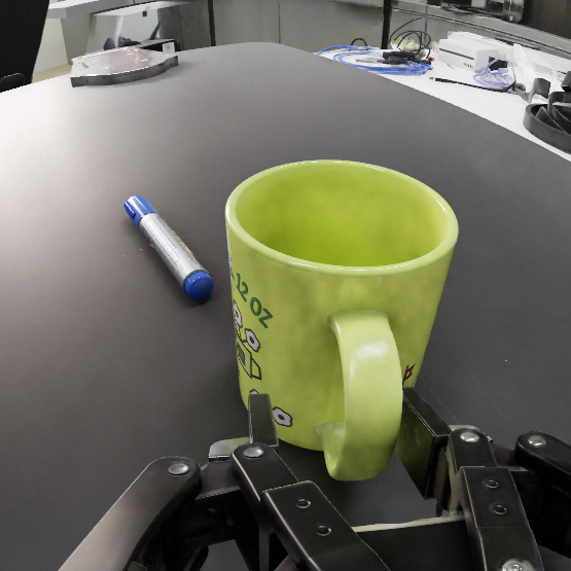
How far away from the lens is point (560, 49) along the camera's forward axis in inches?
57.08

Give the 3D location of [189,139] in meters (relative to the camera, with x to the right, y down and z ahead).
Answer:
(-0.097, -0.154, 0.514)

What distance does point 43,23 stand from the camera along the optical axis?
1.46 meters

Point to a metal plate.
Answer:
(109,68)

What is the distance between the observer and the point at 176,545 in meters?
0.11

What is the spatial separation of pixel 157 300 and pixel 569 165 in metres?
0.47

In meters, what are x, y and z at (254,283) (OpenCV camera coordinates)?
(-0.010, -0.001, 0.172)

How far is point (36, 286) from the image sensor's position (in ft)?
1.01

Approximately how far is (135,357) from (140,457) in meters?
0.06

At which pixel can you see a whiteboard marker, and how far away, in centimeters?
(154, 226), 32.9 centimeters

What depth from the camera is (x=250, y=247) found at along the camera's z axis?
16.4cm

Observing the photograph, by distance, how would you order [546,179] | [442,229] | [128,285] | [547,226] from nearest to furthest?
1. [442,229]
2. [128,285]
3. [547,226]
4. [546,179]

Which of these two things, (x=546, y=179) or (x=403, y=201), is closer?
(x=403, y=201)

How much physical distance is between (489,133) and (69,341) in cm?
51.9

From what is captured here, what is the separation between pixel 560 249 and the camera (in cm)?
35.8

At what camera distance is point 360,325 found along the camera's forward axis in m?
0.15

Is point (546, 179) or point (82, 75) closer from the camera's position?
point (546, 179)

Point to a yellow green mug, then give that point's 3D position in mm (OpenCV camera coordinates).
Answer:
(342, 243), at (27, -20, 241)

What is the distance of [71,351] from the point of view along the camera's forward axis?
25.9 centimetres

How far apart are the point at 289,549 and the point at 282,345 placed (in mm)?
100
